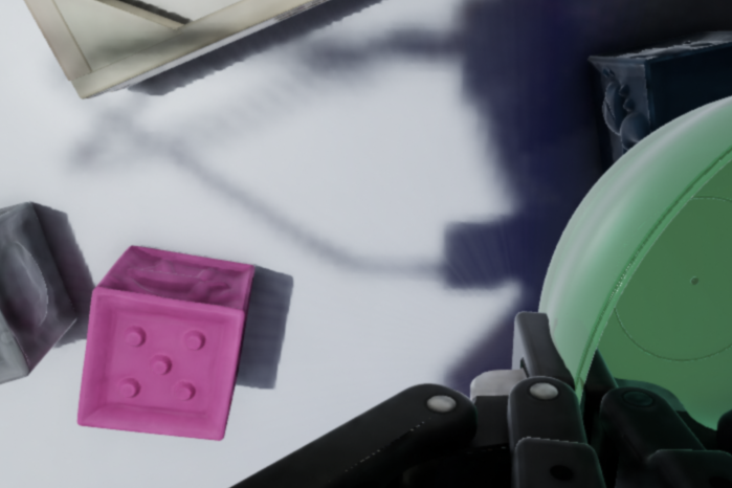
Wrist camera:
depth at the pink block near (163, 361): 252 mm
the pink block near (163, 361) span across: 54 mm
